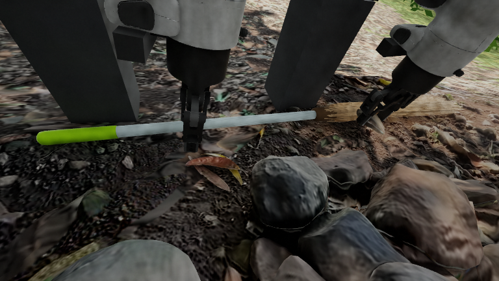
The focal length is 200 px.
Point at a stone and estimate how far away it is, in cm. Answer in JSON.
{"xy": [437, 220], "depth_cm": 25.6}
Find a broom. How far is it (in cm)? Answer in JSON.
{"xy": [67, 137], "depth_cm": 39.6}
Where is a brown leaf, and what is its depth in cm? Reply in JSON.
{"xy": [218, 182], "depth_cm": 41.1}
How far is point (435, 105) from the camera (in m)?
0.684
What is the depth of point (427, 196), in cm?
27.2
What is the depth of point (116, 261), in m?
0.171
